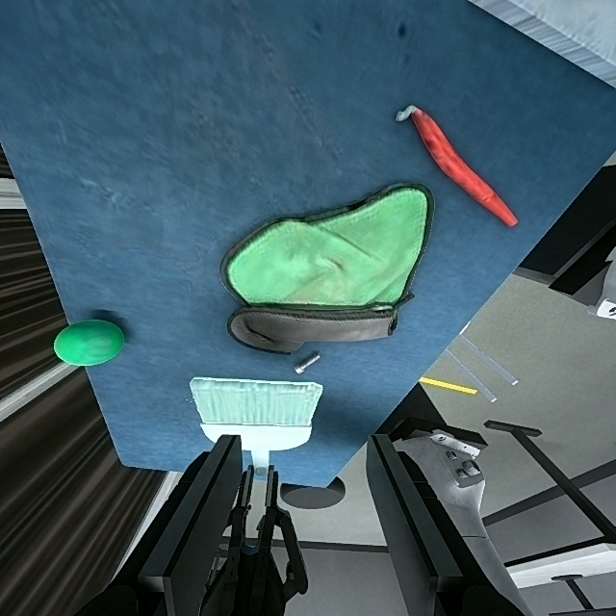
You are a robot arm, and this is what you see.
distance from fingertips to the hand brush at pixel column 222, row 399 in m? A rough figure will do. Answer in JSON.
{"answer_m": 0.13}
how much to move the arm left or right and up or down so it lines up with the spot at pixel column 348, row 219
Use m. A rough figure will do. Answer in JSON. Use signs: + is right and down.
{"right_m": 0.05, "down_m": -0.14}
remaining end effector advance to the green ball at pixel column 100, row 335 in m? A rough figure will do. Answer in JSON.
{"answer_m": 0.17}
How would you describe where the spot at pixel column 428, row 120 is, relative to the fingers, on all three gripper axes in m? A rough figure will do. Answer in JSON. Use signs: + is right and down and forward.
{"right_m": 0.11, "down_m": -0.21, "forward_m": 0.13}
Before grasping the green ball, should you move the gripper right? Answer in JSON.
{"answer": false}
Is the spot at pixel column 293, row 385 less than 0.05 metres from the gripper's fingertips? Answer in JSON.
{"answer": false}
